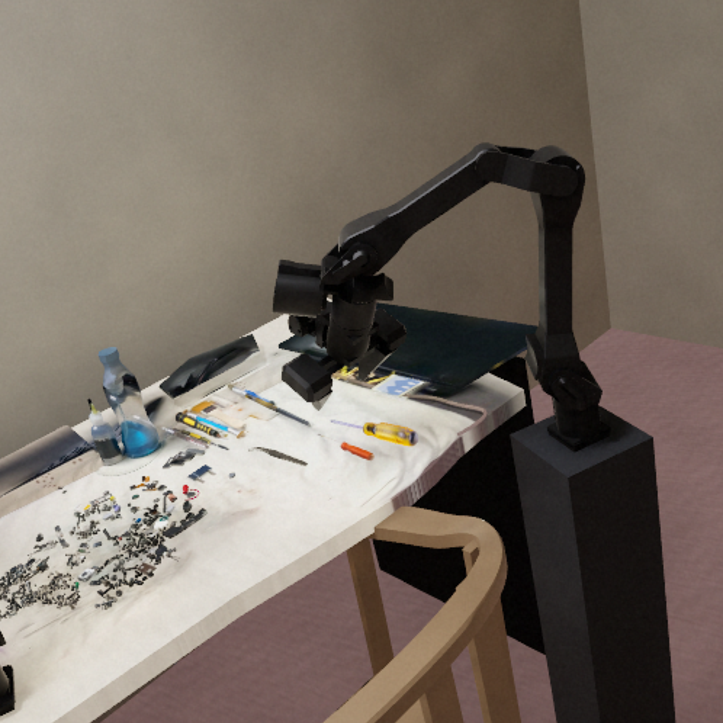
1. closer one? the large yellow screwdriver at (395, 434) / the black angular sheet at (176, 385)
The large yellow screwdriver
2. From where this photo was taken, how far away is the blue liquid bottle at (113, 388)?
134 cm
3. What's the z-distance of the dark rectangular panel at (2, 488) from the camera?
137 cm
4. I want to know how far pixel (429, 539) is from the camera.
106 cm
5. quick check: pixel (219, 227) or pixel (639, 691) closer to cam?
Pixel (639, 691)
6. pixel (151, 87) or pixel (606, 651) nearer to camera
Pixel (606, 651)
